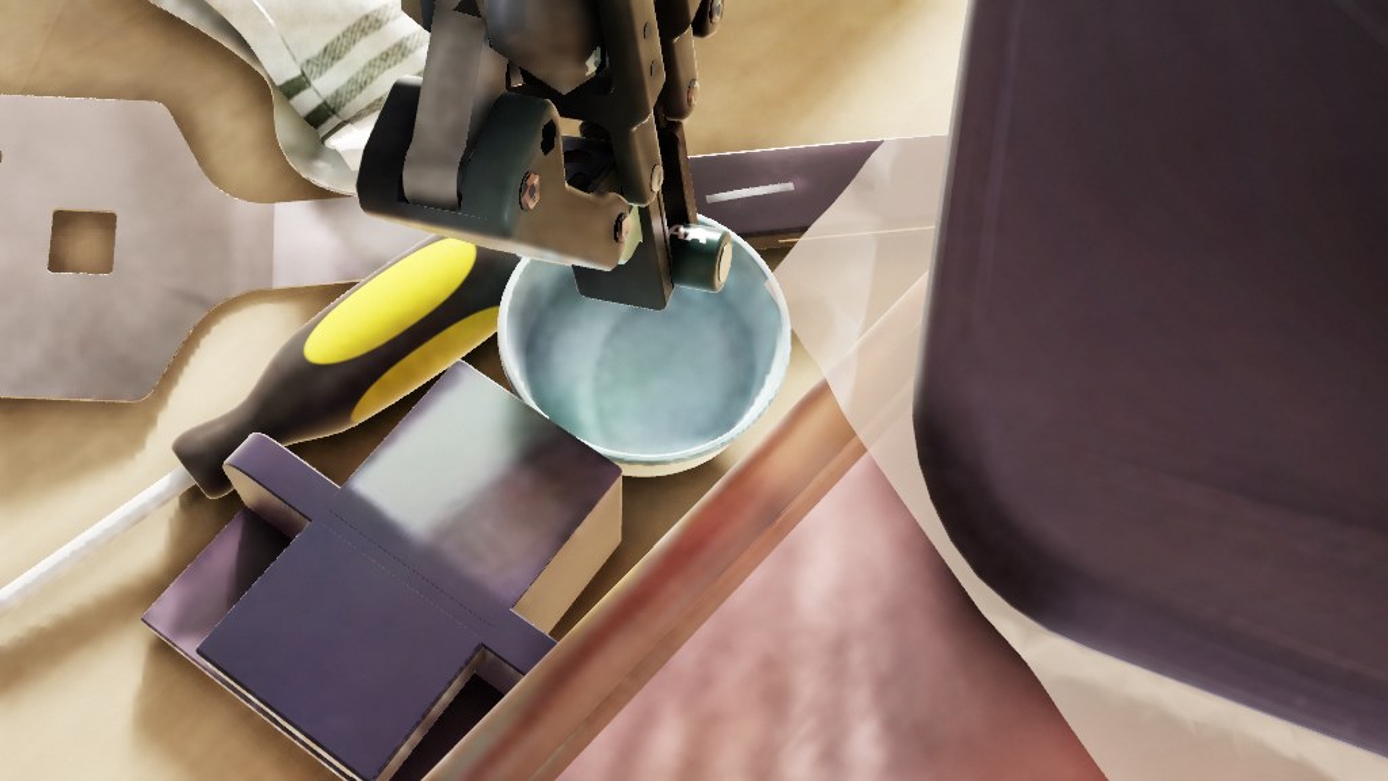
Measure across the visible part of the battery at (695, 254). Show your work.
Physical size ~ 1.4 cm
Edge pixels: (690, 288), (701, 225)
Size in the image = sqrt((701 - 690)**2 + (288 - 225)**2) = 64 px
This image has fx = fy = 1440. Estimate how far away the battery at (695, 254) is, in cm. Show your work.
Distance = focal length * physical size / size in the image = 1440 * 1.4 / 64 = 31.5 cm
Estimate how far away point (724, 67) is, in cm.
42.5
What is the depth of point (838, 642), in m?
0.190
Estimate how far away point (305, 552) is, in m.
0.307
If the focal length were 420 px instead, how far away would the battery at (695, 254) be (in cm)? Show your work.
Distance = focal length * physical size / size in the image = 420 * 1.4 / 64 = 9.2 cm
